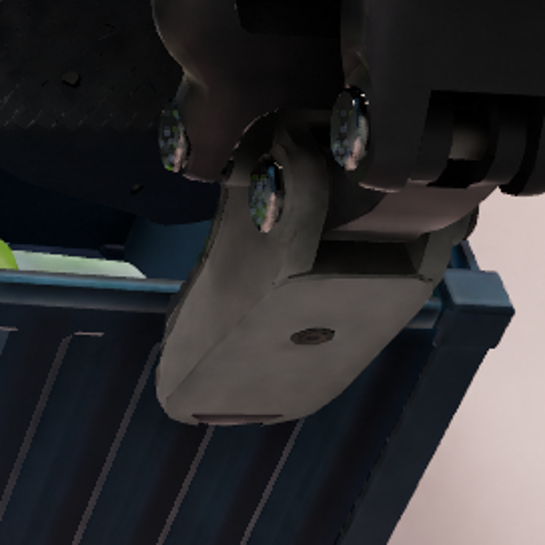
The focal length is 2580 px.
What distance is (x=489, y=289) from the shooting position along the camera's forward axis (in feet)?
1.094

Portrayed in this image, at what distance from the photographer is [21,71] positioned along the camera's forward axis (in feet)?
1.025

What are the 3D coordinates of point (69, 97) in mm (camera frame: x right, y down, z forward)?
(-25, -21, 316)

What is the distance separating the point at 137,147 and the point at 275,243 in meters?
0.057

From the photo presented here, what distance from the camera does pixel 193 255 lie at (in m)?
0.425

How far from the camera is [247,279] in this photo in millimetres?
276

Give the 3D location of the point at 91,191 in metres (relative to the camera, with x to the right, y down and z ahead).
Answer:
(-0.023, -0.010, 0.328)

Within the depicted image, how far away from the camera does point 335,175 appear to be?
0.262 meters

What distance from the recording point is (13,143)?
1.039ft

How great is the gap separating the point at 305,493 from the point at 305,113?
90 millimetres

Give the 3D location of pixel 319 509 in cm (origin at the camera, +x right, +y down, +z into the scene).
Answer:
(0.6, 3.2, 35.1)

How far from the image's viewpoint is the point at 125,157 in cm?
32.3

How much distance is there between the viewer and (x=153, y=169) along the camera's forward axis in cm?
32.7

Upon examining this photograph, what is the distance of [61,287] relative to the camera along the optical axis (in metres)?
0.311
